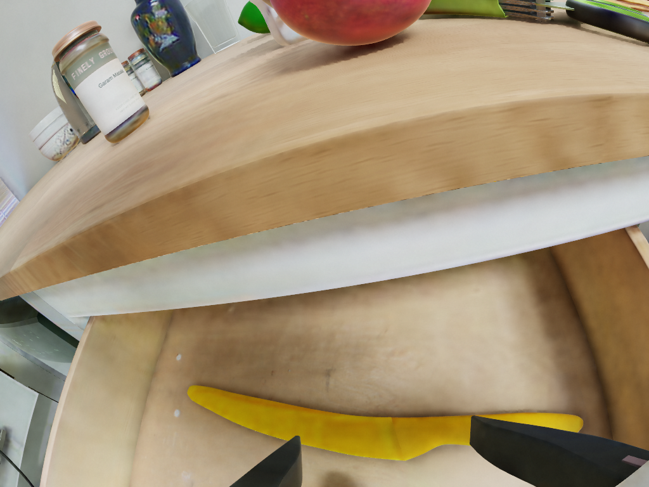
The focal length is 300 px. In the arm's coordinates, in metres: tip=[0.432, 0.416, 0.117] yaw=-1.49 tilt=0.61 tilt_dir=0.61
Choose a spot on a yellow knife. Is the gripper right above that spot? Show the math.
Yellow knife: pixel (404, 430)
Going straight down, the gripper lands at: (405, 452)
Error right in the image ≈ 0.000 m
Error up in the image ≈ 0.016 m
Image right, in the arm's axes = (cos(yaw), sin(yaw)) = (cos(-1.49), sin(-1.49)) = (0.081, -0.997)
Image up, in the arm's axes = (-sin(yaw), cos(yaw)) = (0.997, 0.081)
Move = error right · image right + error up · image up = 0.000 · (0.081, -0.997) + 0.016 · (0.997, 0.081) = (0.016, 0.001) m
Goal = tip + move = (0.432, 0.416) + (0.016, 0.001) = (0.448, 0.417) m
Length of the move = √(0.016² + 0.001²) = 0.016 m
Lined up (within 0.02 m)? 0.016 < 0.02, so yes
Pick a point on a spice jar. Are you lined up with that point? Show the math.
Spice jar: pixel (119, 99)
Going straight down, the gripper lands at: (405, 452)
Error right in the image ≈ -0.151 m
Error up in the image ≈ 0.209 m
Image right, in the arm's axes = (cos(yaw), sin(yaw)) = (cos(-1.49), sin(-1.49)) = (0.081, -0.997)
Image up, in the arm's axes = (-sin(yaw), cos(yaw)) = (0.997, 0.081)
Move = error right · image right + error up · image up = -0.151 · (0.081, -0.997) + 0.209 · (0.997, 0.081) = (0.196, 0.167) m
Goal = tip + move = (0.432, 0.416) + (0.196, 0.167) = (0.628, 0.583) m
Length of the move = √(0.196² + 0.167²) = 0.257 m
Lined up (within 0.02 m)? 0.257 ≥ 0.02, so no
